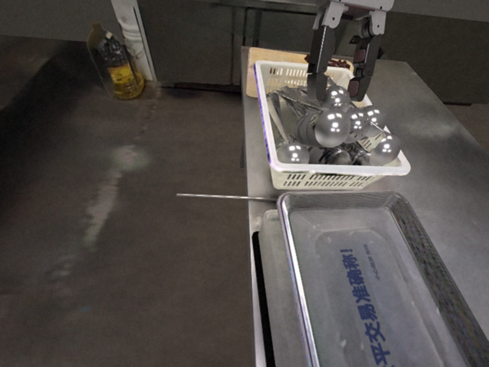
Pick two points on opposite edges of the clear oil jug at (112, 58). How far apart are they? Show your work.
Physical size ≈ 23.7 cm
Opposite edges: (95, 66), (125, 54)
Apparent size = √((125 - 95)² + (66 - 54)²) = 32 px
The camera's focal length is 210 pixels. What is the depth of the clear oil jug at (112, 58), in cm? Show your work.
Depth = focal length × physical size / apparent size = 210 × 23.7 / 32 = 155.5 cm
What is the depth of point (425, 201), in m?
0.57
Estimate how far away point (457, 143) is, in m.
0.72
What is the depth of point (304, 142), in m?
0.49
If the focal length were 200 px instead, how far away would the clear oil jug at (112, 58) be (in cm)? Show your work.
Depth = focal length × physical size / apparent size = 200 × 23.7 / 32 = 148.1 cm
